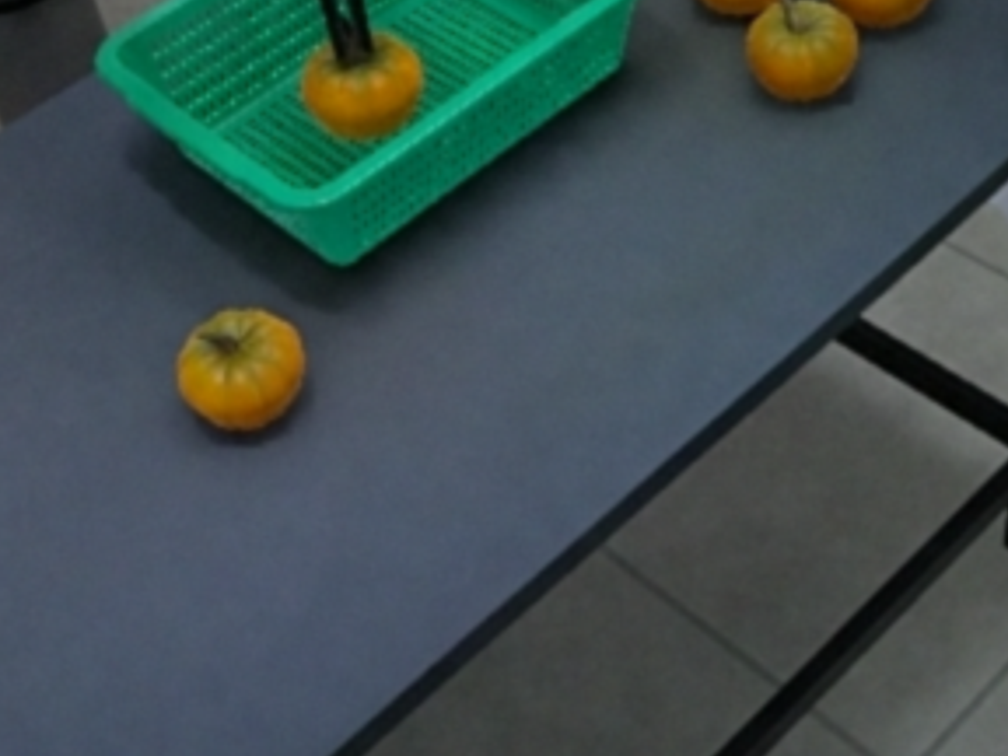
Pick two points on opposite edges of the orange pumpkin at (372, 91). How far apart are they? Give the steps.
Real size ≈ 7.8 cm
Edges: (313, 52), (412, 118)
Size in the image = √((412 - 313)² + (118 - 52)²) = 119 px
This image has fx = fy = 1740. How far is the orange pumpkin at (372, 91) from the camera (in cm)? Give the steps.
Distance from the camera = focal length × real size / size in the image = 1740 × 7.8 / 119 = 114.1 cm
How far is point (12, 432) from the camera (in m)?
1.116
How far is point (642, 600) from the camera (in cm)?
183.0
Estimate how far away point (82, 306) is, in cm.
118.9
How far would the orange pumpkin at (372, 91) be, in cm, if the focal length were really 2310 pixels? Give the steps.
Distance from the camera = focal length × real size / size in the image = 2310 × 7.8 / 119 = 151.4 cm
